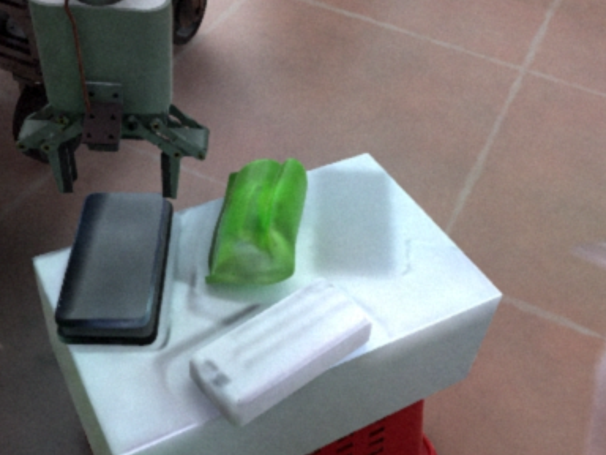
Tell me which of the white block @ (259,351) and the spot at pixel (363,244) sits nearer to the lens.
It's the white block @ (259,351).
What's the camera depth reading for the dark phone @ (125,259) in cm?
About 65.0 centimeters from the camera.
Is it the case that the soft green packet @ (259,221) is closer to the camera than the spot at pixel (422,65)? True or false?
true
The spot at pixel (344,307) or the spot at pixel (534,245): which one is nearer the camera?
the spot at pixel (344,307)
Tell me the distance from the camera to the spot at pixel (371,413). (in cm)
Maybe 71.4 centimeters.
